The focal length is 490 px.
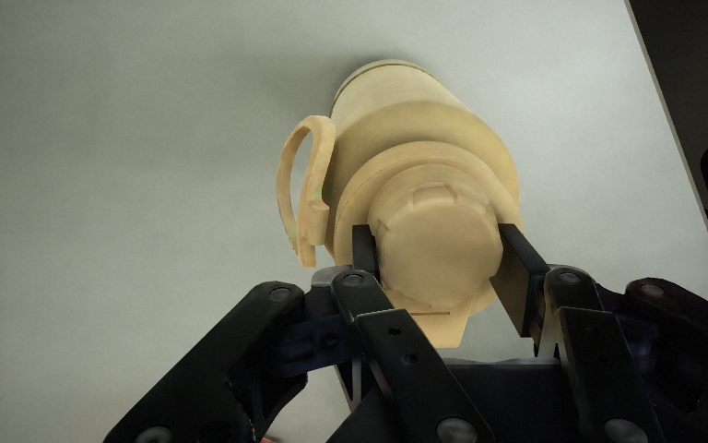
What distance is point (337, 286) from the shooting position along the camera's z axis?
123 mm

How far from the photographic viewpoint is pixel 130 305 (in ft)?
1.524

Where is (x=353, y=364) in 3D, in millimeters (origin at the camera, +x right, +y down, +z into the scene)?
(0, 32, 110)

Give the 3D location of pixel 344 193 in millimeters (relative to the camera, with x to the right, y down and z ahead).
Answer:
(-4, -11, 186)

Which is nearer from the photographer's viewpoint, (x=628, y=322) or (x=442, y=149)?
(x=628, y=322)

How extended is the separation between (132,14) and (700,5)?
135.7 centimetres

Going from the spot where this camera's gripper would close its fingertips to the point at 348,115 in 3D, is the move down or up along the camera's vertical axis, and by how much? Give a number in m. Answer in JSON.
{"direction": "up", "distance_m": 0.059}

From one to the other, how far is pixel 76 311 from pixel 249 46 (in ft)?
0.981

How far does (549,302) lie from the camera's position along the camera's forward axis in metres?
0.118

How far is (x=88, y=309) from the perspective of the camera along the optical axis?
46.7 cm

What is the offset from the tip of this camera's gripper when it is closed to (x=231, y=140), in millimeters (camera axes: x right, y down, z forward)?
(-126, -75, 228)

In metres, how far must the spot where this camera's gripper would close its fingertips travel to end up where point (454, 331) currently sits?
0.033

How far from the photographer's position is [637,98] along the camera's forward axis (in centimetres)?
38.6

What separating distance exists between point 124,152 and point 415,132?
0.303 metres

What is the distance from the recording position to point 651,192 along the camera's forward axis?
416 mm

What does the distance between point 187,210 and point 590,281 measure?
1.196ft

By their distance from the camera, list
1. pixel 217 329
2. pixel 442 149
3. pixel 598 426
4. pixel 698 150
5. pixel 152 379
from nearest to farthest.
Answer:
pixel 598 426, pixel 217 329, pixel 442 149, pixel 152 379, pixel 698 150

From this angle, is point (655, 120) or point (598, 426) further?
point (655, 120)

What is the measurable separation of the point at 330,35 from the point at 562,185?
0.226 m

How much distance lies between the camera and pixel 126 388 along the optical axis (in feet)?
1.651

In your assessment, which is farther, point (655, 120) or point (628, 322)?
point (655, 120)

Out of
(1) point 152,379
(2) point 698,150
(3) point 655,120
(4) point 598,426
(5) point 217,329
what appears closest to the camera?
(4) point 598,426

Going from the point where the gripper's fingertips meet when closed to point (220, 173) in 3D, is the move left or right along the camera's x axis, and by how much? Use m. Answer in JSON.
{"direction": "left", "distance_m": 0.138}

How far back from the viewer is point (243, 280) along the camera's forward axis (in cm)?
45.3

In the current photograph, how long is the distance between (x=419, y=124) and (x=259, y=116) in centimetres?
23.0

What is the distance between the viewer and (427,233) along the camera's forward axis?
148mm

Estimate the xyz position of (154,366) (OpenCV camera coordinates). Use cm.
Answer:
(-19.9, 14.5, 49.3)
